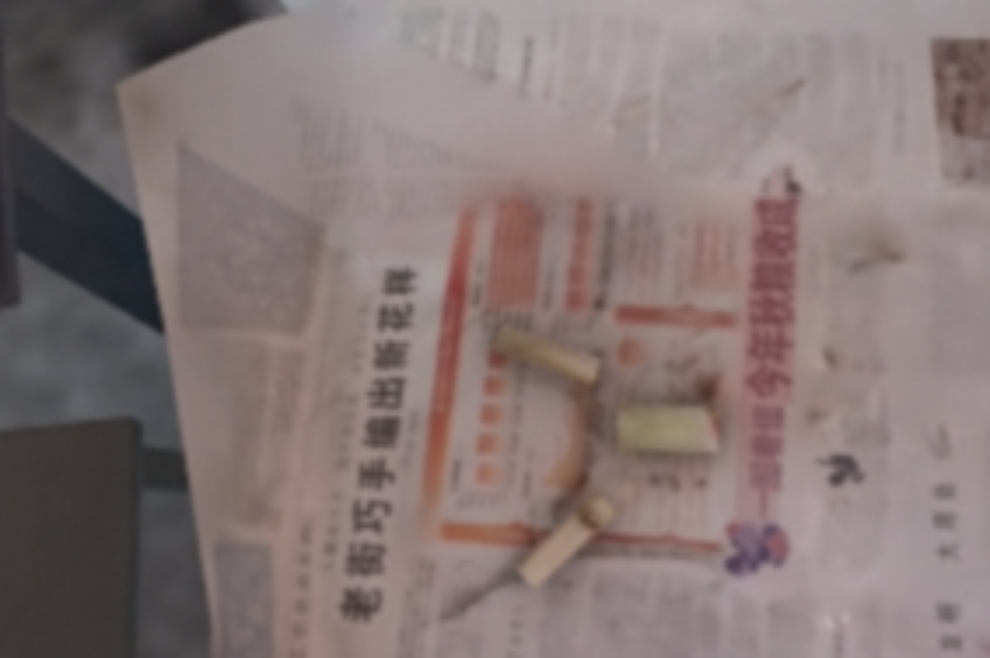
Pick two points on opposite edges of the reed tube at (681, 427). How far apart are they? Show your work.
Actual span ≈ 4.3 cm
Endpoints: (619, 425), (716, 429)
Span in pixels = √((716 − 619)² + (429 − 425)²) = 97 px
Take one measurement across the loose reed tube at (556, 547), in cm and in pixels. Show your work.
Actual span ≈ 4.7 cm
Endpoints: (524, 577), (605, 503)
Span in pixels = √((605 − 524)² + (577 − 503)²) = 110 px
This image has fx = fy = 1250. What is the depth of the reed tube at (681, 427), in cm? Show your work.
Distance from the camera = focal length × actual span ÷ span in pixels = 1250 × 4.3 ÷ 97 = 55.4 cm
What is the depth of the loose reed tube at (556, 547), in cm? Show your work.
Distance from the camera = focal length × actual span ÷ span in pixels = 1250 × 4.7 ÷ 110 = 53.4 cm
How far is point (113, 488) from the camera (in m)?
0.877
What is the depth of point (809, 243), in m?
0.603
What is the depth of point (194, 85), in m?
0.674
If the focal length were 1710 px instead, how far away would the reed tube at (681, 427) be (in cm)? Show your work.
Distance from the camera = focal length × actual span ÷ span in pixels = 1710 × 4.3 ÷ 97 = 75.8 cm
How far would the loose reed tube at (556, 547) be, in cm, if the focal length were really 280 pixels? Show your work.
Distance from the camera = focal length × actual span ÷ span in pixels = 280 × 4.7 ÷ 110 = 12.0 cm
